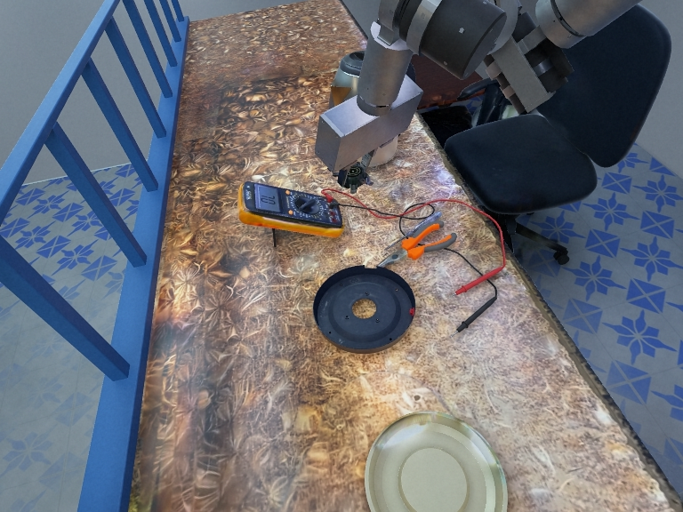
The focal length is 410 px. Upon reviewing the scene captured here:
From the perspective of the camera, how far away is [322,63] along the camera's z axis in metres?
1.271

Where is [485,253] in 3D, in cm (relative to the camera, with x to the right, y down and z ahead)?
(24.1, -0.4, 69.5)

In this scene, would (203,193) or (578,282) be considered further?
(578,282)

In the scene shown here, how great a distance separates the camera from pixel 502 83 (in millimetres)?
597

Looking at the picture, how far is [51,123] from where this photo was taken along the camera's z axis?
52.7cm

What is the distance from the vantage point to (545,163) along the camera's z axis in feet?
5.109

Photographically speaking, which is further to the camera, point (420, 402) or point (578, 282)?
point (578, 282)

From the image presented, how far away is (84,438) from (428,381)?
1.583 m

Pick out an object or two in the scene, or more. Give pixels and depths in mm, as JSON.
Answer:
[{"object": "black round base plate", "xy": [325, 305], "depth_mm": 654}, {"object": "yellow digital multimeter", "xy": [277, 210], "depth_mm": 693}, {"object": "pliers", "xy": [395, 257], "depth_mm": 695}]

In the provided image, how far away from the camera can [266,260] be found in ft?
2.412

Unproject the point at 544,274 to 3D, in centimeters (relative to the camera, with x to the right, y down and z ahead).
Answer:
(91.7, 8.2, 187.1)

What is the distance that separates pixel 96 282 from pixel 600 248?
97.59 inches

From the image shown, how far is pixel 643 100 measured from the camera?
1.241 m

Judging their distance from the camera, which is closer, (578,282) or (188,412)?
(188,412)

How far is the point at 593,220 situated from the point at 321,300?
191.9 centimetres

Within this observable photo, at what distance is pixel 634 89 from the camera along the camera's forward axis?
126.1cm

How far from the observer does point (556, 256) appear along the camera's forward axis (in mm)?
1891

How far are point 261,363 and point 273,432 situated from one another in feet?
0.338
